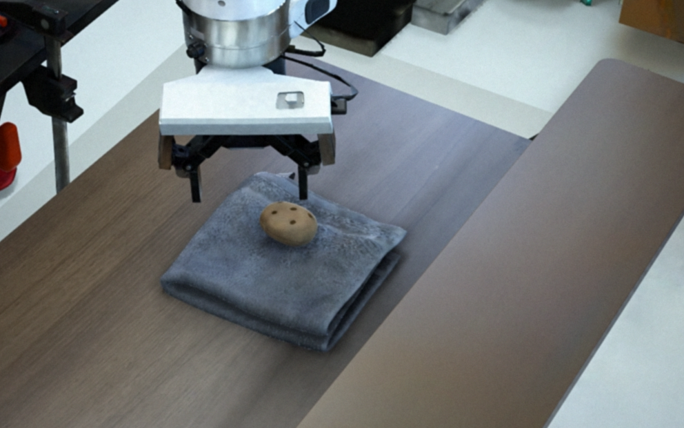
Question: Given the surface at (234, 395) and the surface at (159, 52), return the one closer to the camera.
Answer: The surface at (234, 395), by the look of it.

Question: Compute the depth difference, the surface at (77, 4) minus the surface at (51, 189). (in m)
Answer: That's about -0.97 meters.

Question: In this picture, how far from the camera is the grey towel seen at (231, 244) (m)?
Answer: Estimated at 1.39 meters.

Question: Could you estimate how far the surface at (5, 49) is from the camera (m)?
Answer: Somewhere near 1.52 meters.

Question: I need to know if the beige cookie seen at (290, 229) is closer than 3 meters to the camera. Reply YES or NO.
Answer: YES

